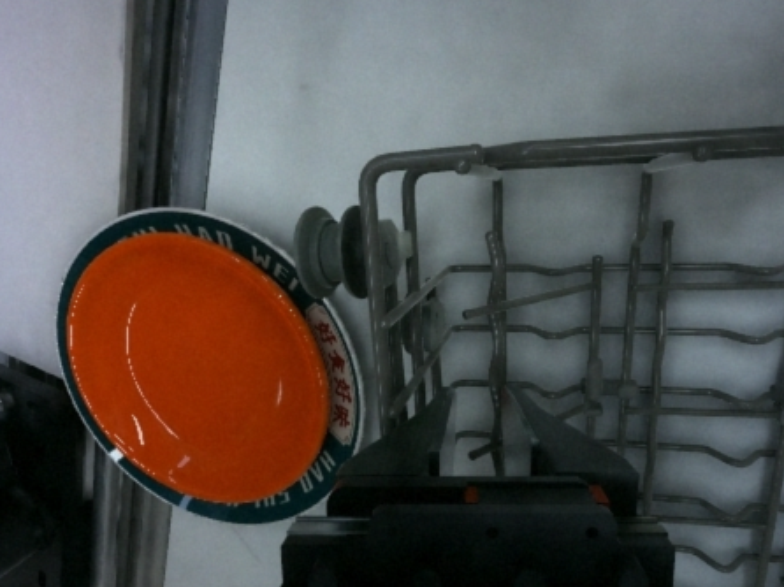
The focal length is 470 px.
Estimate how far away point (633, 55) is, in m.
0.186
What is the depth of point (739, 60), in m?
0.180
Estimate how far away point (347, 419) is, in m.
0.247
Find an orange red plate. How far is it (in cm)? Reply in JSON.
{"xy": [197, 427], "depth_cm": 27.3}
